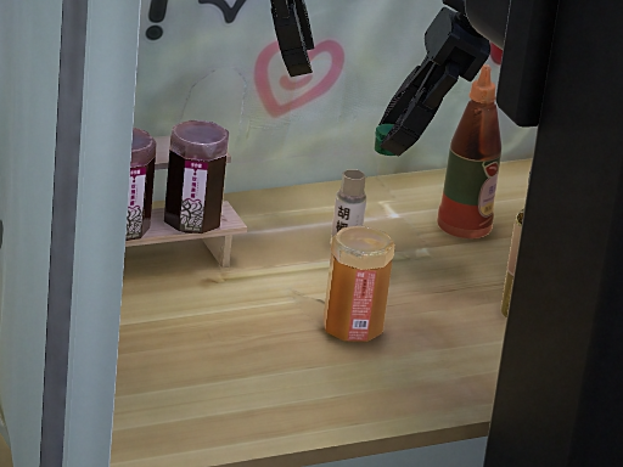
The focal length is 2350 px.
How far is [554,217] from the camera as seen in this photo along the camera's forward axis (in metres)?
2.268

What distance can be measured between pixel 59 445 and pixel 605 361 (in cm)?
61.6

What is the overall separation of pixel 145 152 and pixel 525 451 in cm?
57.0

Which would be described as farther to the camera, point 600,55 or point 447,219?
point 447,219

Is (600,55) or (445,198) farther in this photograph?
(445,198)

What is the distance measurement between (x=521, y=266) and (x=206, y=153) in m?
0.476

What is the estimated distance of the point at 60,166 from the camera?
172.6cm

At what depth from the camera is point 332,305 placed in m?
2.627

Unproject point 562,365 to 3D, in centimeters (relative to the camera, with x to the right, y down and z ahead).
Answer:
(24.5, 12.9, 228.4)

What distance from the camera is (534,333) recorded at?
2.331 meters

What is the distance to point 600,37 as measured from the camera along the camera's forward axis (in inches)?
84.60

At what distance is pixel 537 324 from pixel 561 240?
0.351 ft

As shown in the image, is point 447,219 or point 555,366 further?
point 447,219

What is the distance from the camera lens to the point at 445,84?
8.664ft

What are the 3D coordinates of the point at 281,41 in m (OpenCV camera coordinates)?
(-0.034, -0.217, 2.655)

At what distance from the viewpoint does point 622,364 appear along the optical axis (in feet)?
7.354

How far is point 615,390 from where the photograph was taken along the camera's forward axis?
7.398 ft
